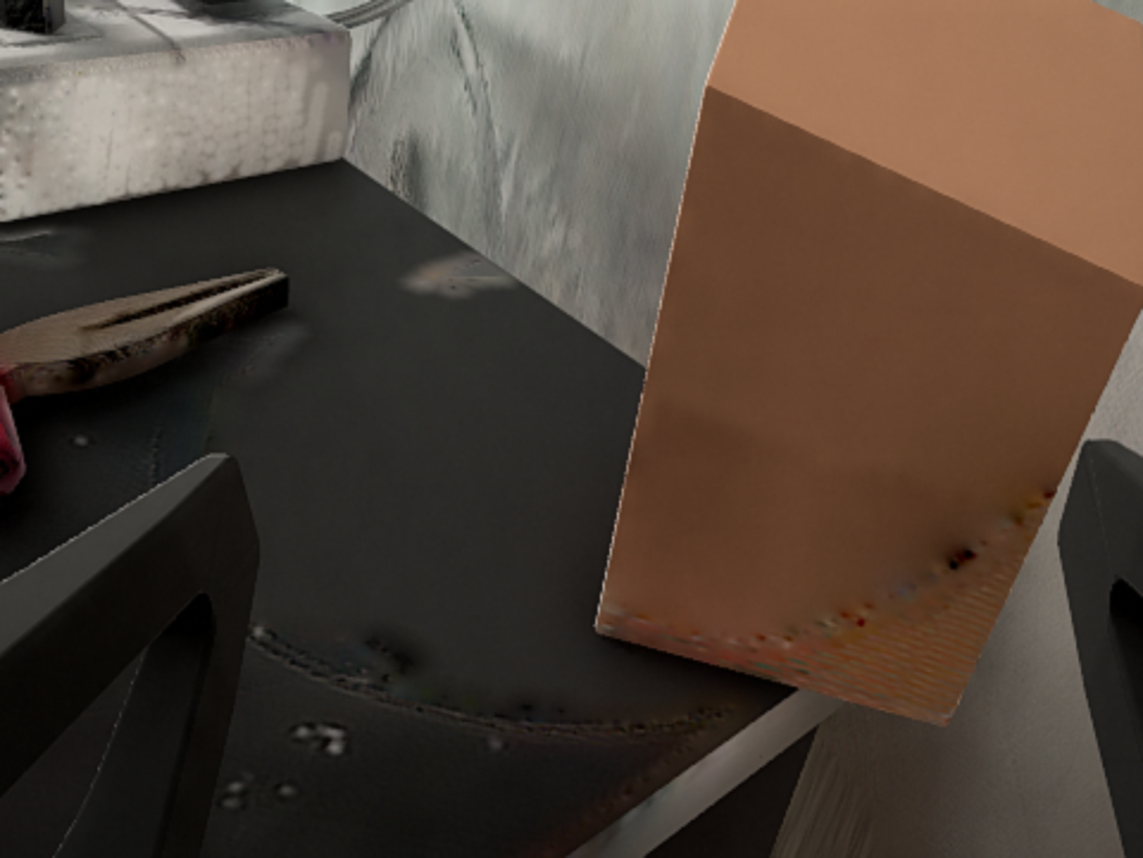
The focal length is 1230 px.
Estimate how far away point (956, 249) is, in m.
0.175
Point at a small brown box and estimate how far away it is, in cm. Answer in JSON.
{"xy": [815, 446], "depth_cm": 19.8}
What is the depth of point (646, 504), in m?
0.211
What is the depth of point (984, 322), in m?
0.180
